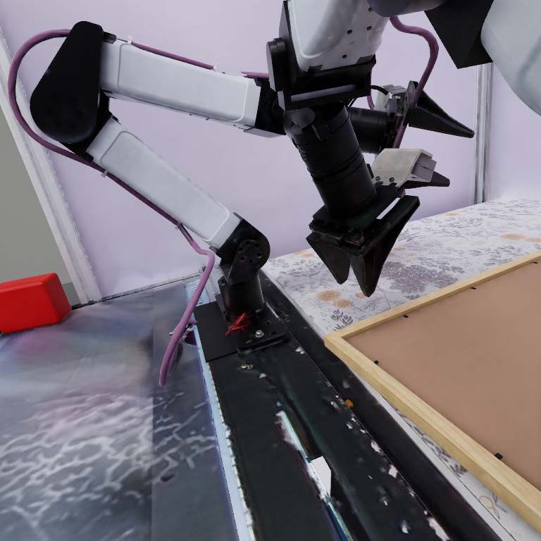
Prompt: Quick sanity check: the red box seen at (37, 299) more than 40 centimetres out from the camera?
Response: Yes

Prompt: How far from the camera would you say pixel (270, 390) is? A rough figure will do.
Response: 38 centimetres

Prompt: depth from camera for pixel (473, 381)
A rough figure will do.
Response: 33 centimetres

Prompt: Tell me how far into the scene pixel (506, 475) sits, measured from the camera. A rough figure will do.
Response: 24 centimetres

